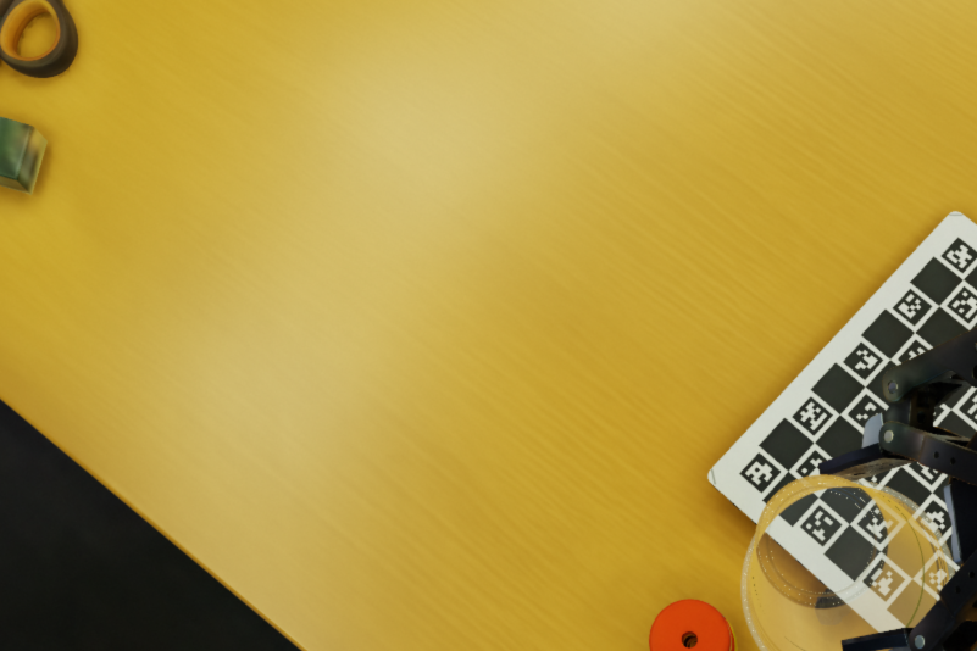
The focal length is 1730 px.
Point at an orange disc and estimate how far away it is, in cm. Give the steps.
Location: (669, 639)
Edge pixels: (649, 641), (730, 641)
Size in the image = 730 − 649 = 81 px
True size ≈ 3.8 cm
Distance from the camera = focal length × true size ÷ size in the image = 1730 × 3.8 ÷ 81 = 81.2 cm
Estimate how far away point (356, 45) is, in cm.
99.7
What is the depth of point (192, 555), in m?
0.891
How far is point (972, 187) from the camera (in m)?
0.940
